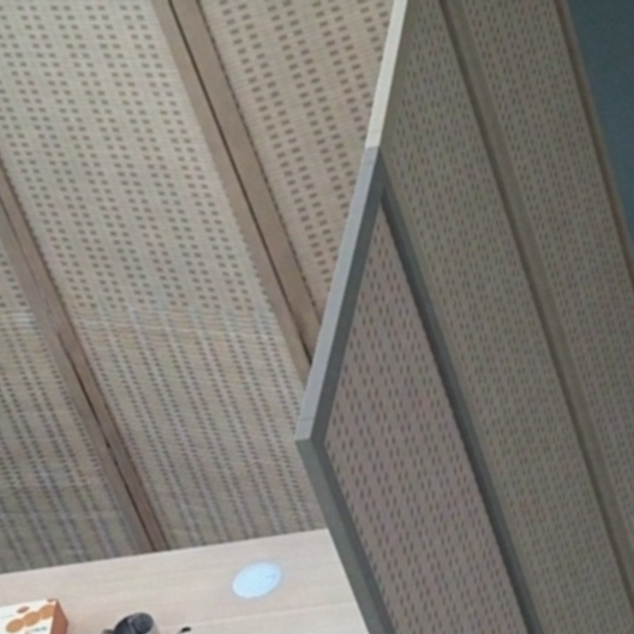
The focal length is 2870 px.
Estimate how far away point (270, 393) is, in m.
4.672
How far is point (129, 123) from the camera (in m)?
4.405
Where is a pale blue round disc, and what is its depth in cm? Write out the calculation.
Position in the image: (256, 575)
Edges: (233, 588), (282, 572)
Apparent size = sqrt((282 - 233)**2 + (588 - 572)**2) = 52 px
True size ~ 7.8 cm
Distance = focal length * true size / apparent size = 2870 * 7.8 / 52 = 430.5 cm
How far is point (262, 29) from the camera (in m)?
4.234
